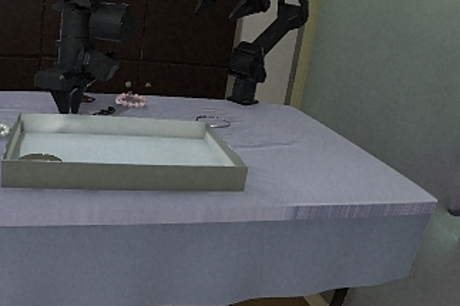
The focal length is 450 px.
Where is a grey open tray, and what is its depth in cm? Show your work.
Location: (174, 155)
Opposite edges: (4, 149), (240, 157)
Apparent size = sqrt((240 - 4)^2 + (157 - 149)^2) = 236 px
Physical size ≈ 36.3 cm
Distance from the camera = focal length * physical size / apparent size = 450 * 36.3 / 236 = 69.2 cm
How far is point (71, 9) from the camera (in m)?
0.722
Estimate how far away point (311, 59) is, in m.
1.617
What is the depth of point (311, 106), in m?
1.633
